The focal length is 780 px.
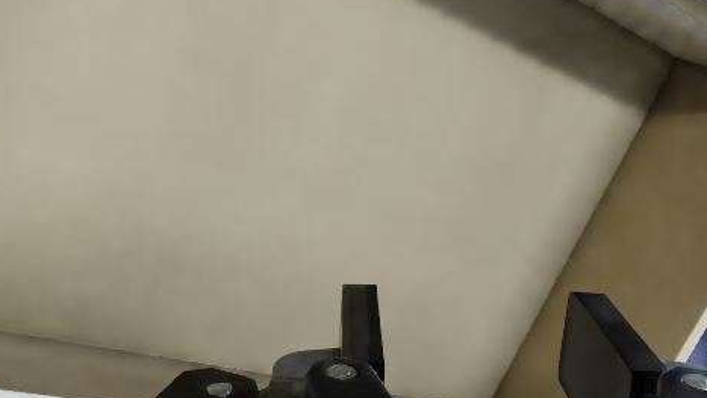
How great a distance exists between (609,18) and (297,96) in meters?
0.187

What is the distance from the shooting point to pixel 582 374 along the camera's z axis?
0.155 metres

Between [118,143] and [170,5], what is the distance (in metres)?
0.066

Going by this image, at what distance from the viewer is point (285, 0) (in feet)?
1.187

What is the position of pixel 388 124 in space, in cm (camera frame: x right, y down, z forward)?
(1.8, -3.9, 40.9)

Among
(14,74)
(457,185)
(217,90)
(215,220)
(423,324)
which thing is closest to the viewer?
(14,74)

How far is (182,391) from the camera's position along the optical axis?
11.3 cm

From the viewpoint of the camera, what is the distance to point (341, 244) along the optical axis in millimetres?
426

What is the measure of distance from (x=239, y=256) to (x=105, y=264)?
0.221ft

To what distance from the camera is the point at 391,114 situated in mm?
407

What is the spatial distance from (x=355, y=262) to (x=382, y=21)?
5.21 inches

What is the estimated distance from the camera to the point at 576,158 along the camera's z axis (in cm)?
47.1

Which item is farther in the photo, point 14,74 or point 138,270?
point 138,270

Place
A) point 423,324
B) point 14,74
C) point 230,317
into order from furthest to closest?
point 423,324 → point 230,317 → point 14,74

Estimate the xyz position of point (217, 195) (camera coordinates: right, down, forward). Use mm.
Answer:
(-67, -1, 385)

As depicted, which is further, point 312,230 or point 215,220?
point 312,230

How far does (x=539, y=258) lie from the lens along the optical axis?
19.32 inches

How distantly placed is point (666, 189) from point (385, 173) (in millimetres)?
168

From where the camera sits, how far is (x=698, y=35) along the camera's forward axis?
36.6 centimetres

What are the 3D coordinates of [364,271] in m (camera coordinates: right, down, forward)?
(0.006, 0.041, 0.439)

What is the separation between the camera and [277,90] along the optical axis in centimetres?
37.7

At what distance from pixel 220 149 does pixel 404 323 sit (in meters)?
0.164

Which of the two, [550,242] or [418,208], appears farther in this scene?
[550,242]
